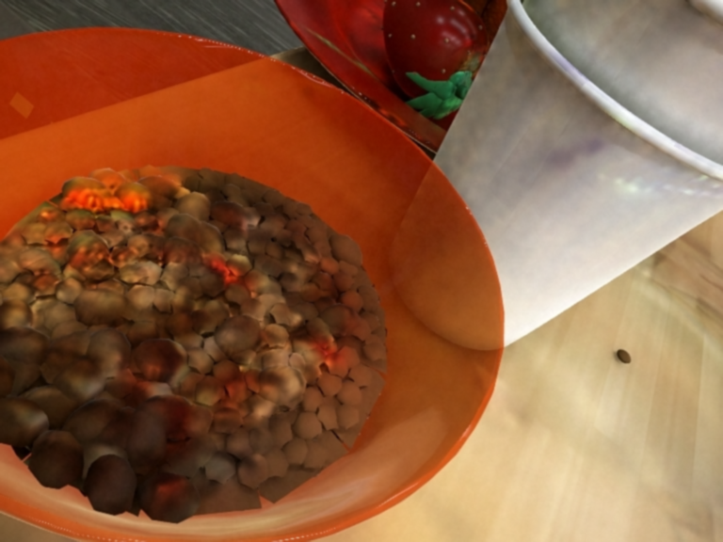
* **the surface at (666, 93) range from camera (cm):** 9
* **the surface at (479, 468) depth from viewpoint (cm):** 14
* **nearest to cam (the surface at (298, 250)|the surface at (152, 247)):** surface at (152, 247)
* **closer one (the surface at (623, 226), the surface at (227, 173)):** surface at (623, 226)
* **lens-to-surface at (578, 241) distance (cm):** 12
